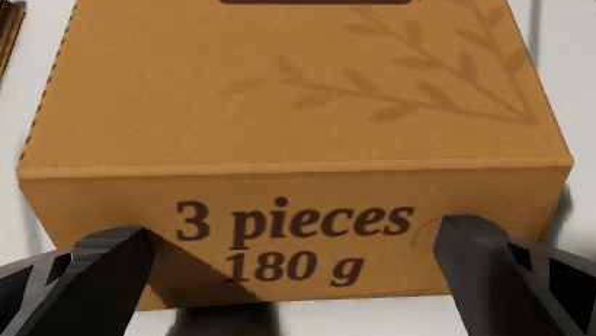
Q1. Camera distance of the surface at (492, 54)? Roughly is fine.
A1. 12 centimetres

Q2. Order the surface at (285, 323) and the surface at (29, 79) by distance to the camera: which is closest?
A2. The surface at (285, 323)

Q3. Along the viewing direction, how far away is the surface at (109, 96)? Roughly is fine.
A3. 12 centimetres

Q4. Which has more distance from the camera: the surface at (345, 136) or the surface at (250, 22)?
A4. The surface at (250, 22)

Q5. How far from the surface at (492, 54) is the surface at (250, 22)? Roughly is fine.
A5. 5 centimetres

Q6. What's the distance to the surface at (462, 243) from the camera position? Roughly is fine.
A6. 11 centimetres

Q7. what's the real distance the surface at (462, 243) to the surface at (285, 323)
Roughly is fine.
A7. 5 centimetres

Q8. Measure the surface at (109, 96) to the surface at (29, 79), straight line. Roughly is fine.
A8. 10 centimetres

